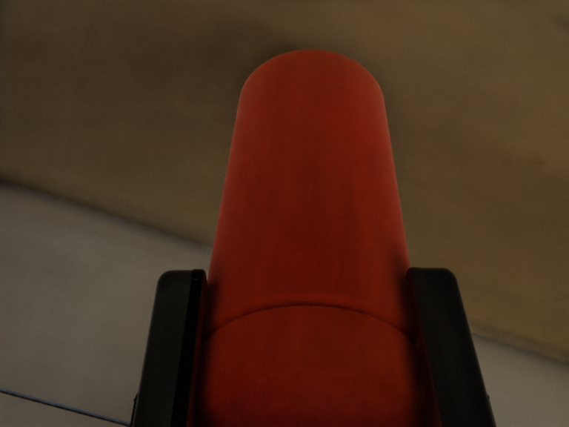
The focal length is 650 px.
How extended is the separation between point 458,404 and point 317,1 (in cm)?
12.2

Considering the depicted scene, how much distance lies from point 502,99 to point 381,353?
128 mm

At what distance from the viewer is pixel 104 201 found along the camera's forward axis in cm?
22.0

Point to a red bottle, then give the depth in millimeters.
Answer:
[318, 222], 99 millimeters

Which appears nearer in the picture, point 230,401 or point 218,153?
point 230,401

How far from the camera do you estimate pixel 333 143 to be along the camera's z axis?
116 millimetres

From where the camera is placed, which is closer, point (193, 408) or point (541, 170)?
point (193, 408)

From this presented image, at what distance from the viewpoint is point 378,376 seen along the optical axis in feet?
0.27

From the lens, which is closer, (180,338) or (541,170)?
(180,338)

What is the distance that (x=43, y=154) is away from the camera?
20.7 cm

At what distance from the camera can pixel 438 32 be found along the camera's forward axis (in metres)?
0.18

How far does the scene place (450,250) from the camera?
229 millimetres

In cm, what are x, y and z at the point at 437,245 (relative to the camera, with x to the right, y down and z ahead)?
(5.4, 1.1, 22.8)

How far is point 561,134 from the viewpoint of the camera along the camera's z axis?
197 mm

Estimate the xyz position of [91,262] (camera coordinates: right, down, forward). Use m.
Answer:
(-0.060, 0.015, 0.202)

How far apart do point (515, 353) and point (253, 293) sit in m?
0.20

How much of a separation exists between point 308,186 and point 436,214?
122 millimetres

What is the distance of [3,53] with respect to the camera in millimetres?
181
